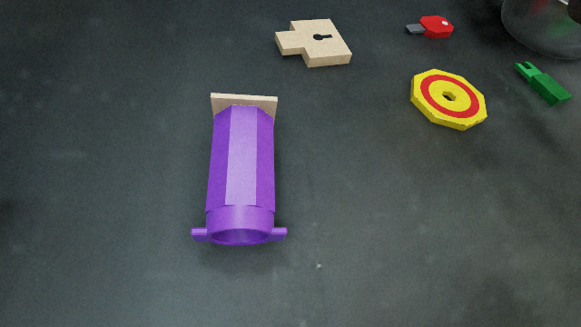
Question: Please determine whether the yellow octagonal disc at 452,113 is closer to the camera than the fork at 535,82.
Answer: Yes.

Question: Tell me how far into the scene the housing at 241,218 sits, measured from the camera.
Answer: 12 cm.

Question: Estimate depth: the beige plate at 321,38.
Answer: 24 cm.

Question: What's the camera's distance to pixel 78,183?
Answer: 16 cm.

Question: In this image, which is closer: pixel 104,116 or the key at 443,28?
Answer: Pixel 104,116.

Question: What's the length of the vector from the fork at 535,82 to the key at 443,28?
Answer: 9 cm.

